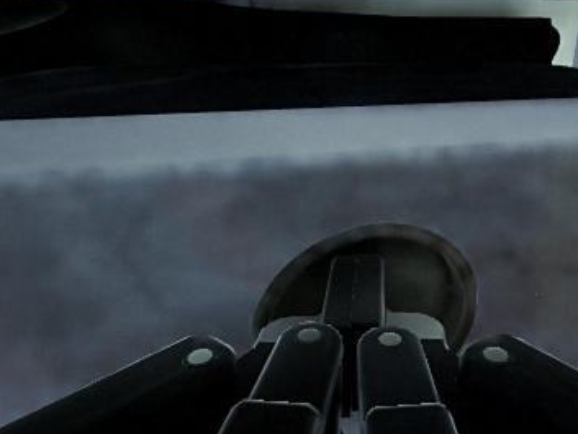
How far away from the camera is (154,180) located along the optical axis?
0.368ft

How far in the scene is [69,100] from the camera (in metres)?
0.356

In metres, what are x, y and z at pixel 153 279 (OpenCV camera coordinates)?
(-0.029, 0.013, 0.124)

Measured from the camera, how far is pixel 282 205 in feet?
0.389

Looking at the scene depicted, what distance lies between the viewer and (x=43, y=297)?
12.3cm

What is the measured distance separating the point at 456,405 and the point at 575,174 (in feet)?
0.242

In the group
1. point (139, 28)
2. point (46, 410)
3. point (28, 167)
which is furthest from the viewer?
point (139, 28)

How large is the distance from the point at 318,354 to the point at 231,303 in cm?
4.3

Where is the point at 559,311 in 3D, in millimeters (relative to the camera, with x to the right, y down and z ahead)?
(82, 29, 148)

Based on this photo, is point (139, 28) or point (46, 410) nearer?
point (46, 410)

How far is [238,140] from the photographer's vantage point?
122mm

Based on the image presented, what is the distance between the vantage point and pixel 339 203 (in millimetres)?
120

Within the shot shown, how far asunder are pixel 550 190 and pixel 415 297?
4.9cm

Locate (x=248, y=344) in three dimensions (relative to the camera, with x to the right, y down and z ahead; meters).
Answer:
(-0.009, 0.031, 0.137)

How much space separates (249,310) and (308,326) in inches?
1.37

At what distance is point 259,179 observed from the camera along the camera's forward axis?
115mm

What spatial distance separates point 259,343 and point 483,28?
61.6cm

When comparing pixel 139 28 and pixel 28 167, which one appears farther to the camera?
pixel 139 28

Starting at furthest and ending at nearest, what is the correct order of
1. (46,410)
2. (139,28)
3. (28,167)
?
(139,28) > (28,167) > (46,410)

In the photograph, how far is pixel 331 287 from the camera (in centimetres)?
12.0

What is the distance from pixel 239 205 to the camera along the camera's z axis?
4.62 inches

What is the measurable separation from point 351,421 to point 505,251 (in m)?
0.068
